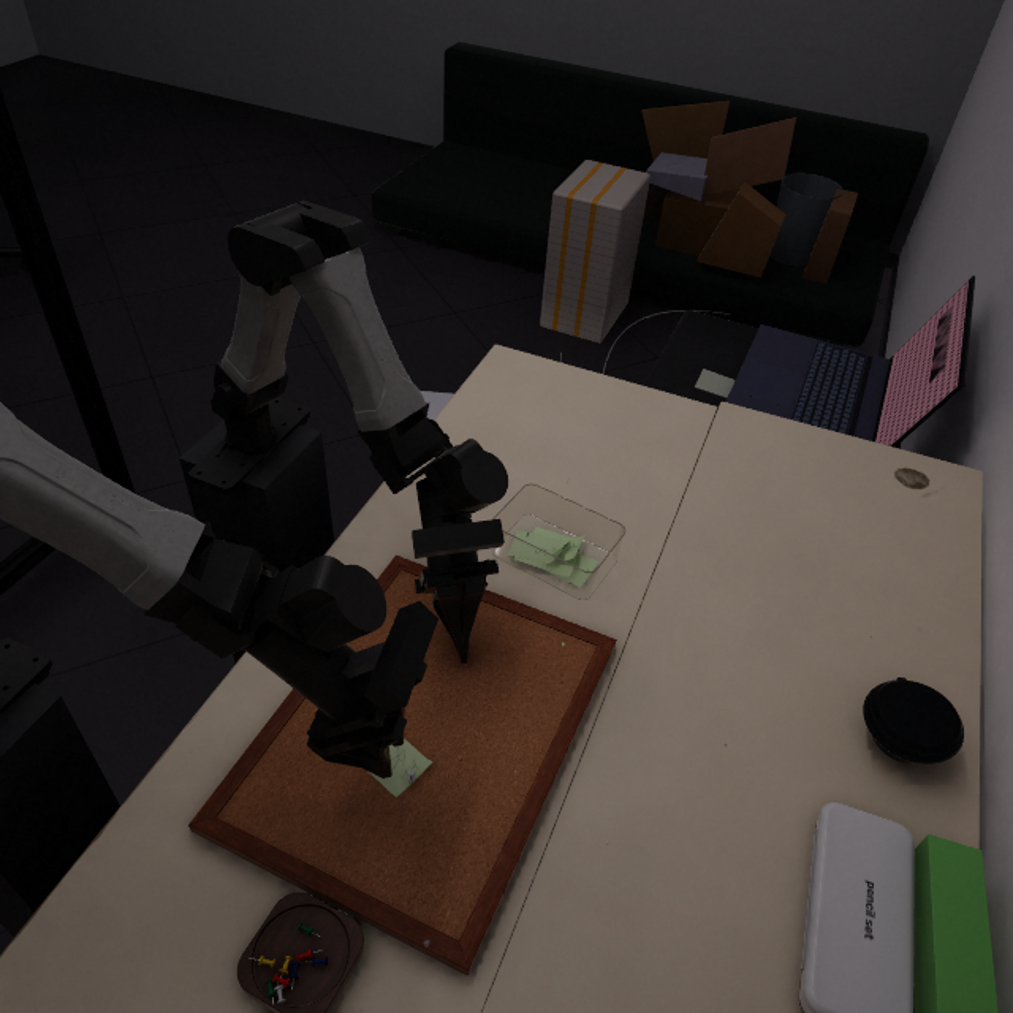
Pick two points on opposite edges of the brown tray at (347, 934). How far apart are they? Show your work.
True size ≈ 9.2 cm
Edges: (256, 932), (346, 984)
Size in pixels = sqrt((346 - 256)^2 + (984 - 932)^2) = 104 px
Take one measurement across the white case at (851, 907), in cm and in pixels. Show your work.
True size ≈ 9.7 cm
Edges: (807, 907), (914, 909)
Size in pixels = sqrt((914 - 807)^2 + (909 - 907)^2) = 107 px
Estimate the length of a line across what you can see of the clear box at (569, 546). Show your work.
True size ≈ 16.2 cm
Edges: (499, 511), (612, 567)
Size in pixels = sqrt((612 - 499)^2 + (567 - 511)^2) = 126 px
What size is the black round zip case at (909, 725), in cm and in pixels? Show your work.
True size ≈ 9.0 cm
Edges: (883, 752), (941, 694)
Size in pixels = sqrt((941 - 883)^2 + (752 - 694)^2) = 82 px
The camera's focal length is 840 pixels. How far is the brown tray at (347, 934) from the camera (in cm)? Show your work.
Distance from the camera = focal length * true size / size in pixels = 840 * 9.2 / 104 = 74.3 cm
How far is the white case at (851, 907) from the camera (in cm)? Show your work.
Distance from the camera = focal length * true size / size in pixels = 840 * 9.7 / 107 = 76.1 cm
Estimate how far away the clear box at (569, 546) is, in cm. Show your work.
Distance from the camera = focal length * true size / size in pixels = 840 * 16.2 / 126 = 108.0 cm
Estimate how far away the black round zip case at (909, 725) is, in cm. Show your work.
Distance from the camera = focal length * true size / size in pixels = 840 * 9.0 / 82 = 92.2 cm
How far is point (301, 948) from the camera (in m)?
0.736
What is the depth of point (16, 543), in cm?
209.0
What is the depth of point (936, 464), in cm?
129.4
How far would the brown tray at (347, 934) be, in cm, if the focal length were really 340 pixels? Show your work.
Distance from the camera = focal length * true size / size in pixels = 340 * 9.2 / 104 = 30.1 cm
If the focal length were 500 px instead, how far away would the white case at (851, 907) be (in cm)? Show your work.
Distance from the camera = focal length * true size / size in pixels = 500 * 9.7 / 107 = 45.3 cm
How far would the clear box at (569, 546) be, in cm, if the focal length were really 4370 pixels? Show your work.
Distance from the camera = focal length * true size / size in pixels = 4370 * 16.2 / 126 = 561.9 cm
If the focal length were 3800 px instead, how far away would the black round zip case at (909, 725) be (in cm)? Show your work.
Distance from the camera = focal length * true size / size in pixels = 3800 * 9.0 / 82 = 417.1 cm
